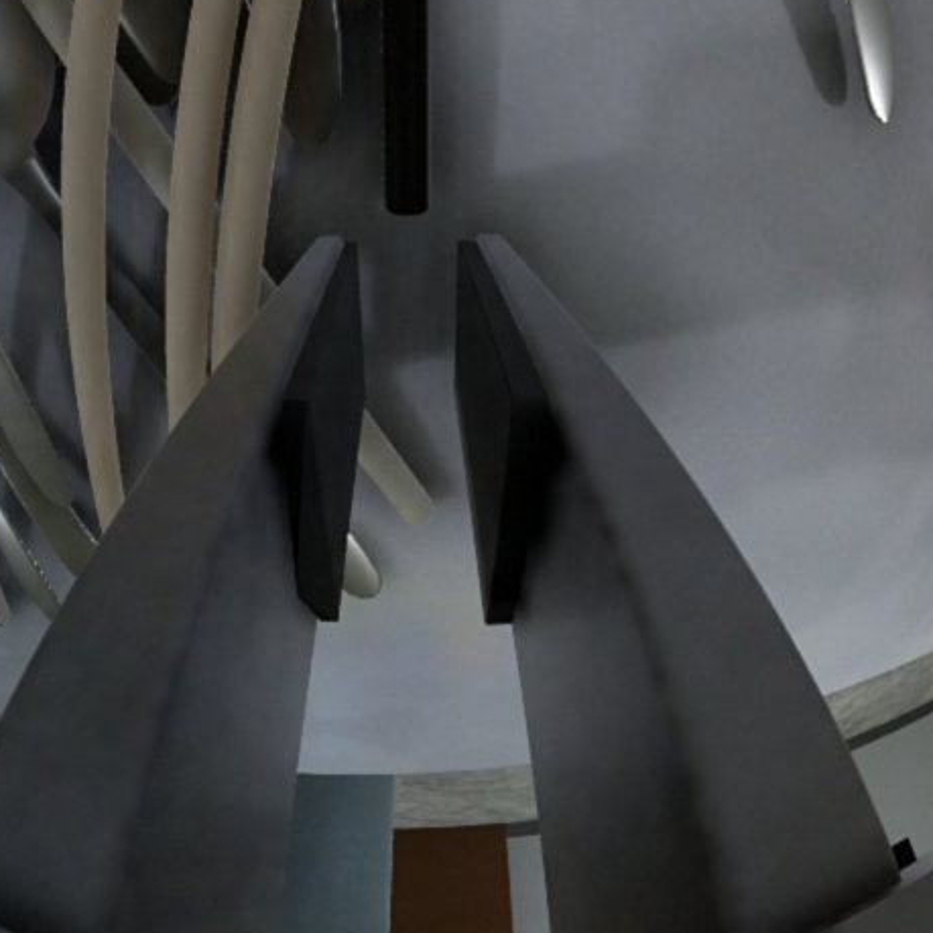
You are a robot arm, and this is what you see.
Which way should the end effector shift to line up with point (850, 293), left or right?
Right.
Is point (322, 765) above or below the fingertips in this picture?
Below.
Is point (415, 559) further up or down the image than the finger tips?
Down.
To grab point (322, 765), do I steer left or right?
Left.
